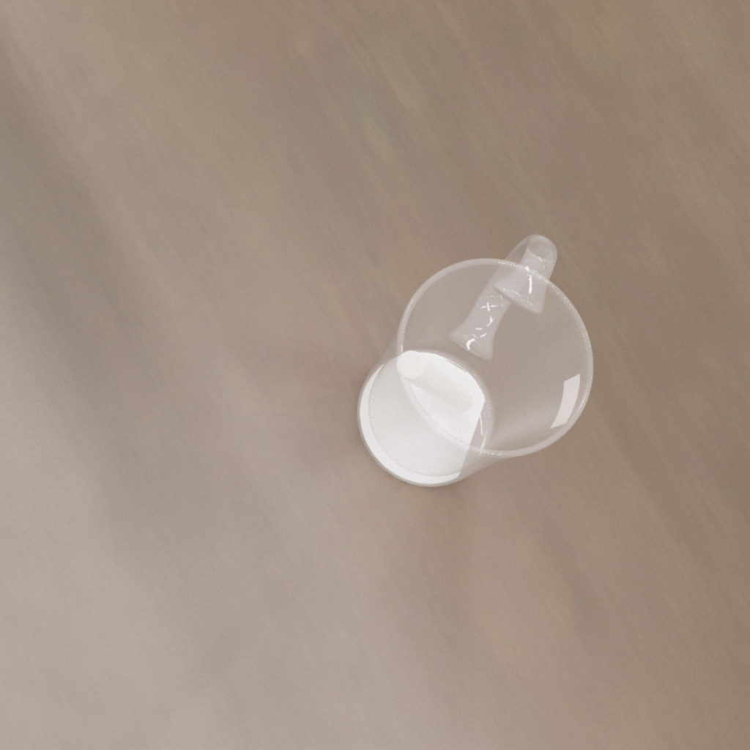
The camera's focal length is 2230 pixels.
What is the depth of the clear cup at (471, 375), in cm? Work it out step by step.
Actual span ≈ 8.0 cm
Opposite edges: (433, 275), (503, 459)
Apparent span = √((503 − 433)² + (459 − 275)²) = 197 px
Depth = focal length × actual span ÷ apparent span = 2230 × 8.0 ÷ 197 = 90.6 cm
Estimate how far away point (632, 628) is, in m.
1.000
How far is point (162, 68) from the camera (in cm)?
101.2
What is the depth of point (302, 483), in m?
0.977
